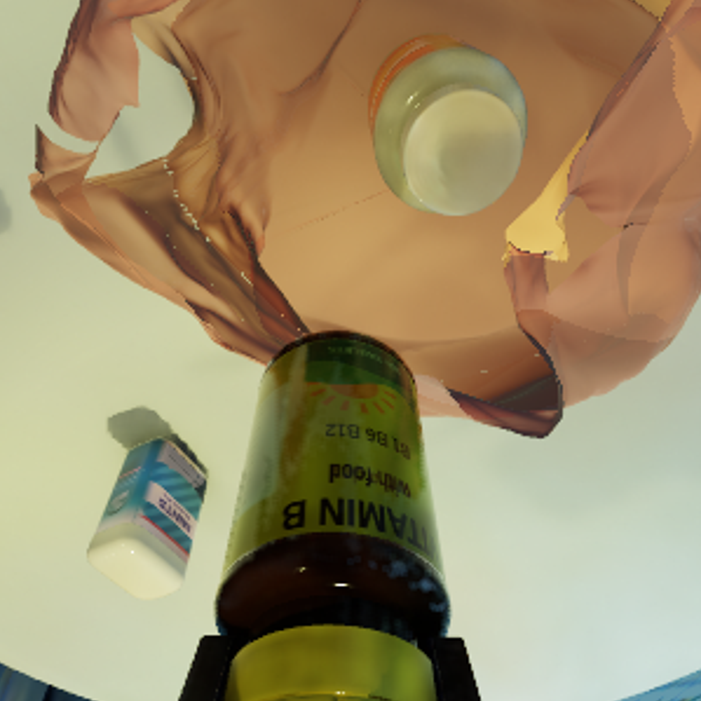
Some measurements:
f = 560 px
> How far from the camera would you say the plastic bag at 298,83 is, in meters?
0.254
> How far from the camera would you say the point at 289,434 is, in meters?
0.128
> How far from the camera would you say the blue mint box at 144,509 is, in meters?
0.331
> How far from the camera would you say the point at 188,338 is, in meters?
0.346
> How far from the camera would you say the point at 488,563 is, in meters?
0.478
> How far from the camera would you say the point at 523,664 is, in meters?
0.579
